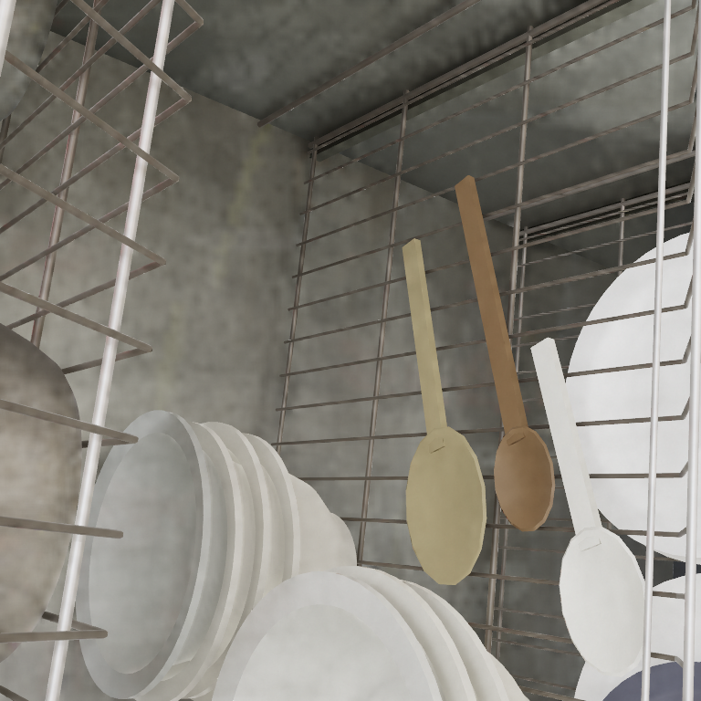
Operator: i need the depth for the wire dish rack near [134, 213]
Robot: approx. 0.264 meters
Operator: how far away is point [549, 501] from the camera in this shot
Robot: approx. 0.453 meters
Operator: I'd like the distance from the camera to the brown wooden spoon near [514, 475].
Robot: approx. 0.481 meters
Operator: What's the z-distance of the white spoon near [613, 633] from the camera?
Robot: approx. 0.413 meters
